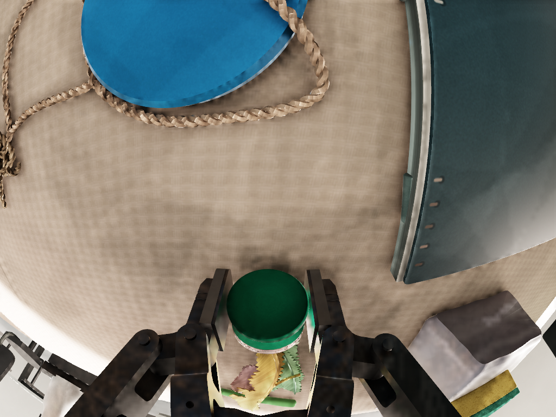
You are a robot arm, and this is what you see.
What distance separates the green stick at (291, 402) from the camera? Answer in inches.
Estimated at 8.7 inches.
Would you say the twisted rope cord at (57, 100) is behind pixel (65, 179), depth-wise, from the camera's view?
no
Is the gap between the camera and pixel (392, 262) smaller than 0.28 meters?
yes
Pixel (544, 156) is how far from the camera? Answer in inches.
Roughly 3.3 inches from the viewpoint.
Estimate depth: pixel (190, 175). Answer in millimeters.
Pixel (190, 175) sits about 110 millimeters away.
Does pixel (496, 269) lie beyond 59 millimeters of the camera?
yes
